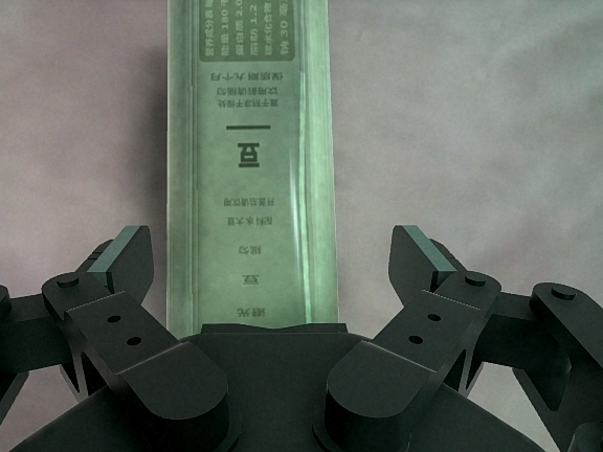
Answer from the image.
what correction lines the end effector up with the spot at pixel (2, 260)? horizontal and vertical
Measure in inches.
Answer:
4.7 inches to the left and 0.8 inches down to line up with the spot at pixel (2, 260).
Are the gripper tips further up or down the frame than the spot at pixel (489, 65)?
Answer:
In the frame, the gripper tips appear further down.
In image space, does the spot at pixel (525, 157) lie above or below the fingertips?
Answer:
In the photo, the spot at pixel (525, 157) is above the fingertips.
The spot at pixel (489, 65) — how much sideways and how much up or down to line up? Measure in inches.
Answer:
Slide 4.1 inches to the right and 2.4 inches up.
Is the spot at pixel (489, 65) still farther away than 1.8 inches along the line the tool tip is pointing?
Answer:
yes
